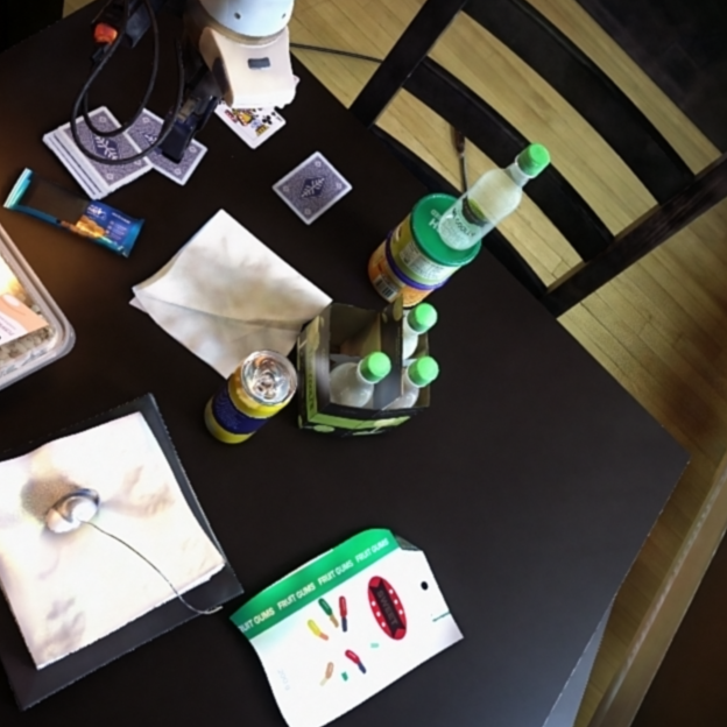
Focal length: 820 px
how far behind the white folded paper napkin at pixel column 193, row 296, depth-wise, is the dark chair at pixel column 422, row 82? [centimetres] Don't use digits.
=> thirteen centimetres
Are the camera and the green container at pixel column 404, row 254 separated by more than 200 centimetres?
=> no
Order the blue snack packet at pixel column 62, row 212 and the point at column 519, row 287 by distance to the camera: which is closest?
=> the blue snack packet at pixel column 62, row 212
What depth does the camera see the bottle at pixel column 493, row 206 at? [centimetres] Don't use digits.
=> eighty-two centimetres
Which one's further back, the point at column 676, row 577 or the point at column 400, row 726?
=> the point at column 676, row 577
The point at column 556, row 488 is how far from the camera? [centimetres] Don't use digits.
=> one hundred one centimetres
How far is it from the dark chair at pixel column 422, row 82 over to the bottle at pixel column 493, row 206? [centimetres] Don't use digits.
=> twenty-nine centimetres
